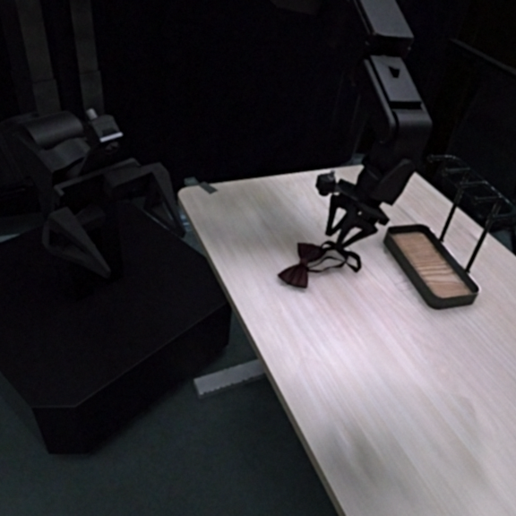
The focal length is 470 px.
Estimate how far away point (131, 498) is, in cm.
112.0
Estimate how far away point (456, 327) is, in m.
0.783
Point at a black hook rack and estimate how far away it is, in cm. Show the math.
Pixel: (434, 279)
Endpoints: (416, 290), (480, 176)
Apparent size = √((480 - 416)² + (290 - 176)²) = 131 px
Real size ≈ 22.2 cm
Distance from the camera = focal length · real size / apparent size = 470 · 22.2 / 131 = 79.6 cm
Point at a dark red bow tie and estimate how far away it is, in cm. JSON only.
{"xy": [298, 271], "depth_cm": 80.7}
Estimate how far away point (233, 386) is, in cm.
138.3
